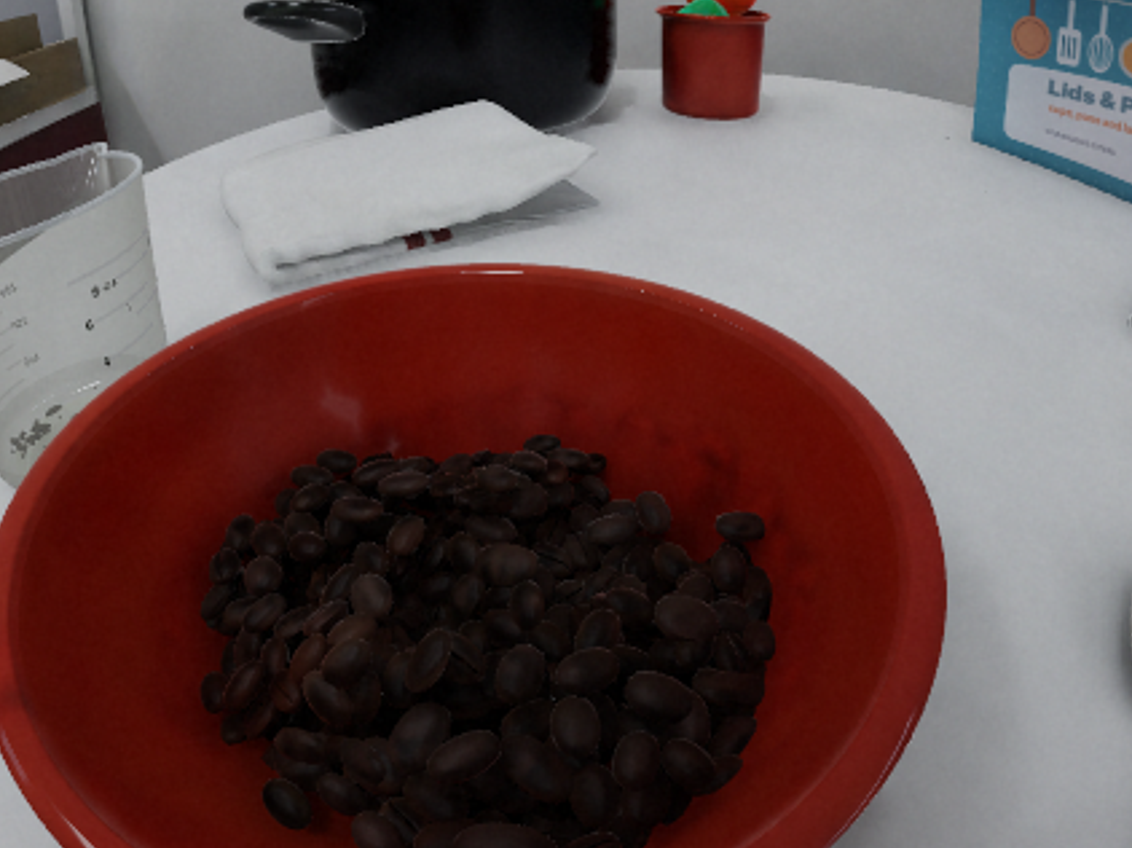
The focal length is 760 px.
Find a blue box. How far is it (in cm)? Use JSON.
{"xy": [1106, 17], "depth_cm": 37.3}
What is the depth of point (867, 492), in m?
0.12
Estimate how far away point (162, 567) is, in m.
0.14
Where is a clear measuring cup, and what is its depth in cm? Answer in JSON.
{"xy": [71, 315], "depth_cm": 17.3}
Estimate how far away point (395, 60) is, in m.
0.47
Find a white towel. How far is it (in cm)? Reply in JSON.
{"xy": [304, 194], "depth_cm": 37.7}
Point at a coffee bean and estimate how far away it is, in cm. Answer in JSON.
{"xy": [572, 680], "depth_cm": 11.8}
